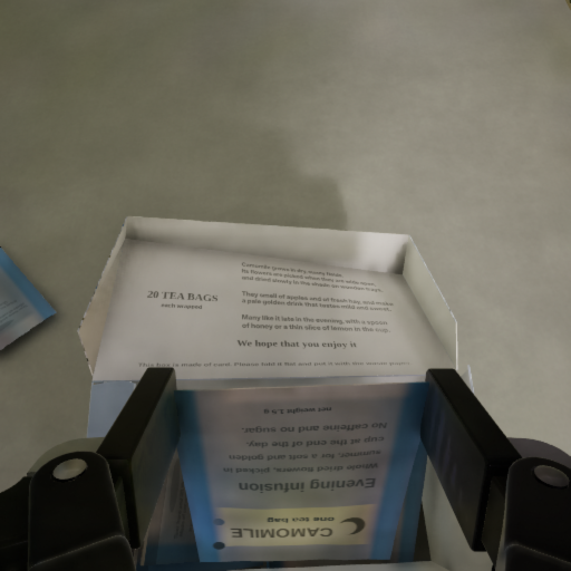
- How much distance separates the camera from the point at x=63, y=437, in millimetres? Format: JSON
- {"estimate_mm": 231}
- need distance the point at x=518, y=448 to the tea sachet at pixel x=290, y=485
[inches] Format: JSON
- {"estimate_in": 2.7}
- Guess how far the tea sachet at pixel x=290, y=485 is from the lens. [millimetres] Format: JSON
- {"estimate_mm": 133}
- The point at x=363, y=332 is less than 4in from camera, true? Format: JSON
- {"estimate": false}
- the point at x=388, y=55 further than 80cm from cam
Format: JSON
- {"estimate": false}
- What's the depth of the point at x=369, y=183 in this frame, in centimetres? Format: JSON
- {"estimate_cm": 30.5}
